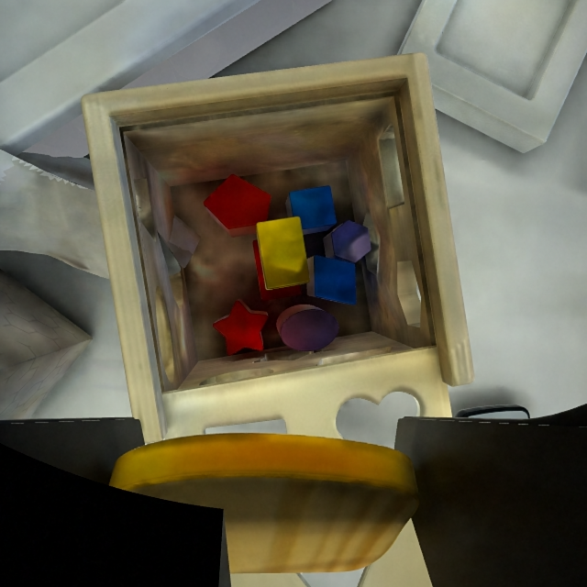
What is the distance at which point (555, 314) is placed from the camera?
0.352 metres

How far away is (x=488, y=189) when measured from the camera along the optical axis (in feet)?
1.135

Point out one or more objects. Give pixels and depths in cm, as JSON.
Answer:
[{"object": "red star block", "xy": [240, 336], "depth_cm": 29.0}, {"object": "blue square block", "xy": [311, 212], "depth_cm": 29.2}, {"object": "yellow oblong block", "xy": [283, 255], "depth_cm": 25.3}, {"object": "purple oval block", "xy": [311, 322], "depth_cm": 27.5}, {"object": "red pentagon block", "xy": [226, 204], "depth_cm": 27.0}, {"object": "purple hexagon block", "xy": [352, 237], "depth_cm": 29.4}]

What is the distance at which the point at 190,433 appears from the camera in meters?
0.205

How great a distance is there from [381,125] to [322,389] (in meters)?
0.133

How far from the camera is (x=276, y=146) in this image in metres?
0.265

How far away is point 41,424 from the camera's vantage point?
7.5 cm

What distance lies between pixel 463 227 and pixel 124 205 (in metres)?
0.245

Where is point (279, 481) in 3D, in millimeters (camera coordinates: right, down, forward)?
(-3, 34, 88)

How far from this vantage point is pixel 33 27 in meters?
0.205

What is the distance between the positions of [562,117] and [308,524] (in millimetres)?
358

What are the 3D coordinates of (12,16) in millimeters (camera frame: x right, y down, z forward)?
(-119, -118, 204)

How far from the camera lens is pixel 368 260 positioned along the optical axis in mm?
317

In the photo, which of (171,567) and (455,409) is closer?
(171,567)

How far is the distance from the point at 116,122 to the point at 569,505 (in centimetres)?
19.7

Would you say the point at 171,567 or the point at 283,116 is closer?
the point at 171,567

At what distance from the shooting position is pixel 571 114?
1.148 feet

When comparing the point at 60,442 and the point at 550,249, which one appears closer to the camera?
the point at 60,442
